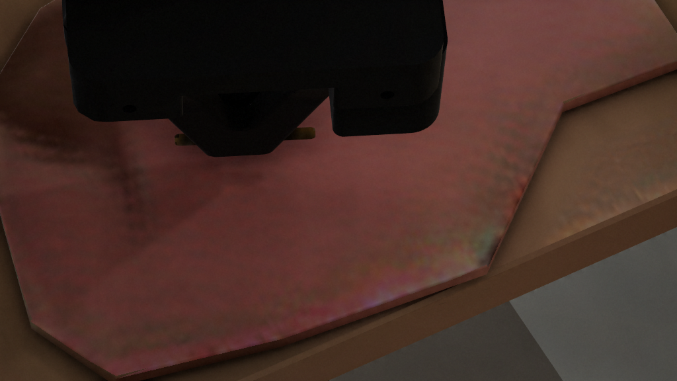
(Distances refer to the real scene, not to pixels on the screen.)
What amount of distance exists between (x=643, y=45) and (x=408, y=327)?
8.5cm

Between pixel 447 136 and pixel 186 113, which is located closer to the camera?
pixel 186 113

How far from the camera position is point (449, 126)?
57.5cm

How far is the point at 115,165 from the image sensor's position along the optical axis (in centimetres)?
56.6

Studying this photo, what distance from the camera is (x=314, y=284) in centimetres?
55.4

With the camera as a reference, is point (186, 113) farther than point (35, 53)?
No

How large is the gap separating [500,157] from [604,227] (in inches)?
1.08

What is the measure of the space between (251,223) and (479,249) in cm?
4.9

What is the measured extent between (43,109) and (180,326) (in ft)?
0.203

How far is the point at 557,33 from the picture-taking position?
1.929 feet

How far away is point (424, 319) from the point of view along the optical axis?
565mm

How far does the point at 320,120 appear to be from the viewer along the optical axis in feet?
1.886

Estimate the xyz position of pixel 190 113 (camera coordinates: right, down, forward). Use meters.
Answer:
(-0.030, -0.016, 0.533)

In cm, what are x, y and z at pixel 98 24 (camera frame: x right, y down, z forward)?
(-4.2, -2.9, 45.1)

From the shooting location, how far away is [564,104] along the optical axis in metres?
0.581

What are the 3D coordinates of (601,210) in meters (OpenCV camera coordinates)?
(0.058, 0.004, 0.572)

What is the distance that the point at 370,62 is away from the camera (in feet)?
1.472

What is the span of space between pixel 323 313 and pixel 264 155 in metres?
0.040

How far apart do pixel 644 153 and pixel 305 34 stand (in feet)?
0.491

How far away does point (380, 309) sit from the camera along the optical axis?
55.6 cm

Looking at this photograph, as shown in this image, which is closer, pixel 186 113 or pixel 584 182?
pixel 186 113
